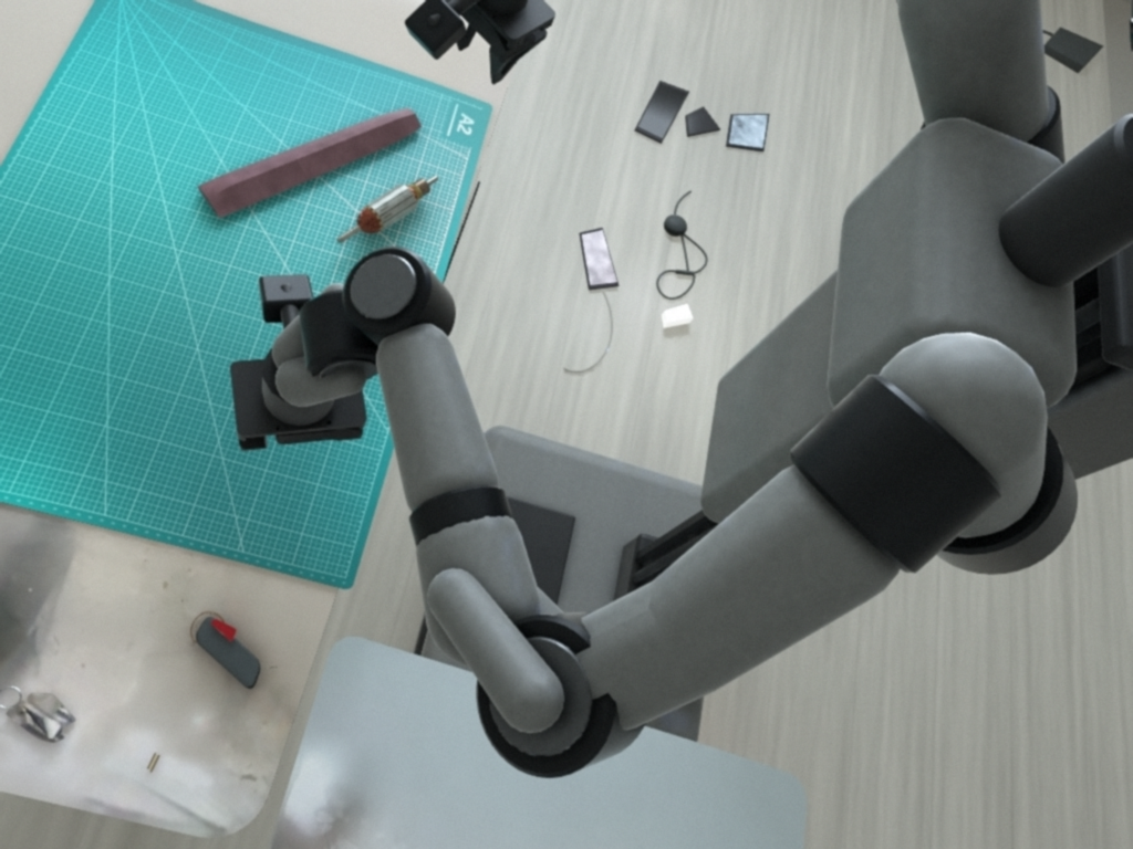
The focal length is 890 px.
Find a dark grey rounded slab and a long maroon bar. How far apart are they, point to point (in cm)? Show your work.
Dark grey rounded slab: at (212, 630), depth ≈ 78.2 cm
Long maroon bar: at (325, 157), depth ≈ 97.8 cm
Offset across the image ≈ 47.6 cm
Depth offset = 97.8 - 78.2 = 19.6 cm
Straight-line distance = √(offset across the image² + depth offset²) = √(47.6² + 19.6²) = 51.5 cm
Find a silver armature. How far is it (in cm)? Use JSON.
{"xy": [366, 221], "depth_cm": 95.2}
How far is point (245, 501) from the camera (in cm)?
83.8
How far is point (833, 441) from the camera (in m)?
0.442
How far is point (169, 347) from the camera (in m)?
0.870
